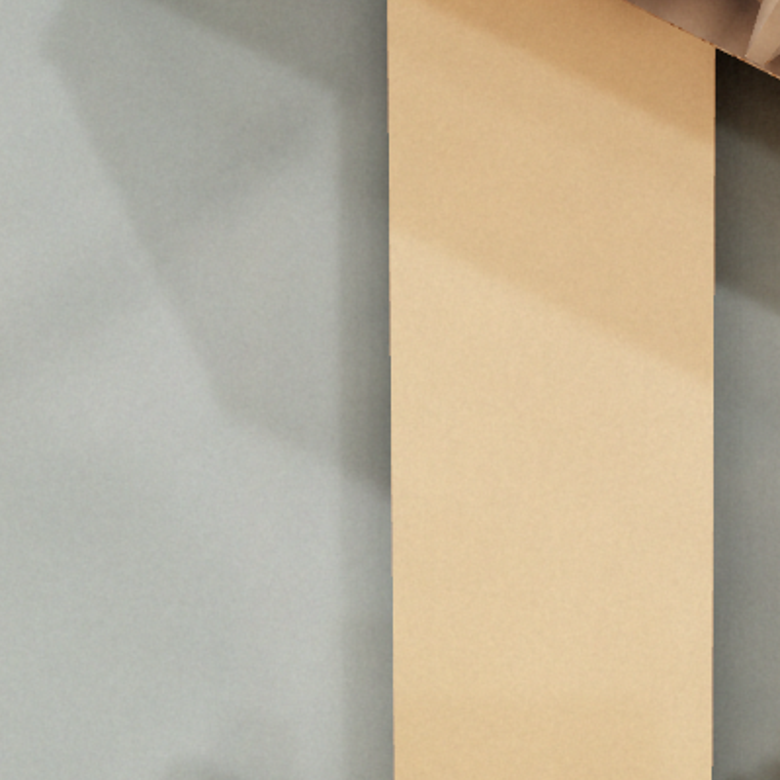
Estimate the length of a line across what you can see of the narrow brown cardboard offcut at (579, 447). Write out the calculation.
Actual size ≈ 2.6 cm
Endpoints: (391, 447), (713, 447)
Size in the image = 713 − 391 = 322 px
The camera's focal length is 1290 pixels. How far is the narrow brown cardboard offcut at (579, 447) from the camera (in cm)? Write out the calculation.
Distance from the camera = focal length × actual size ÷ size in the image = 1290 × 2.6 ÷ 322 = 10.4 cm
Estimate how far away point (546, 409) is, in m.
0.103
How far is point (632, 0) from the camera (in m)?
0.101
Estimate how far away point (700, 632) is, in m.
0.104
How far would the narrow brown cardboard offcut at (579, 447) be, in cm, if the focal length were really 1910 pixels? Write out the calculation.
Distance from the camera = focal length × actual size ÷ size in the image = 1910 × 2.6 ÷ 322 = 15.4 cm
